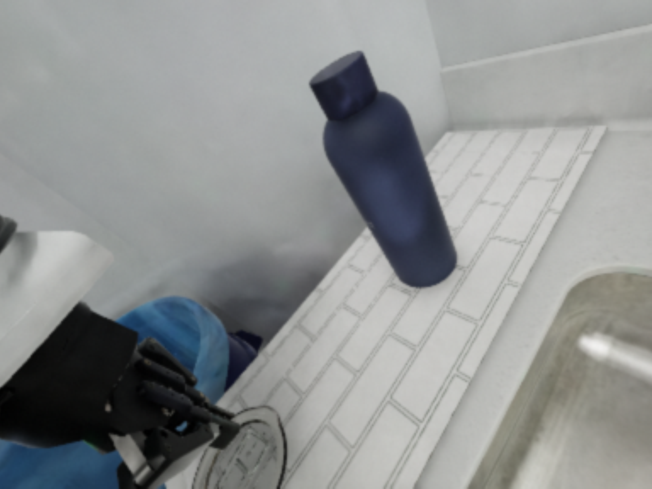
Prompt: Is the spot at (x=41, y=77) nearer to the point the photo was taken from than the dark blue bottle located at (x=377, y=175)? Answer yes or no.
Response: no

Prompt: Is the spot at (x=376, y=391) nearer to the point the photo was taken from than the spot at (x=11, y=197)? Answer yes or no.
Response: yes

Prompt: Is the spot at (x=311, y=167) nearer to the point the photo was taken from than the spot at (x=289, y=92)? Answer yes or no.
Response: no

